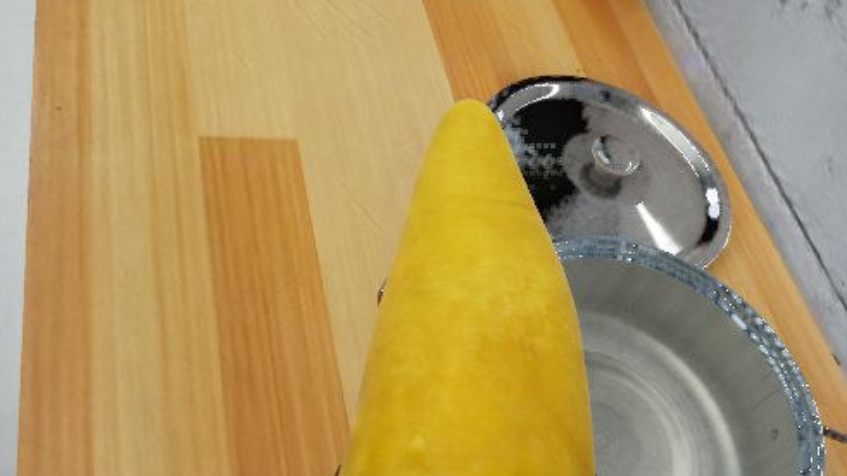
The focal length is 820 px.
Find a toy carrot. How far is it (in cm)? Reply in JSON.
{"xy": [473, 294], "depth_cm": 11.7}
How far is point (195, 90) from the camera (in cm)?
26.5
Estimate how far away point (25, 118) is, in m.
0.962
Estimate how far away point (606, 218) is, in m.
0.280
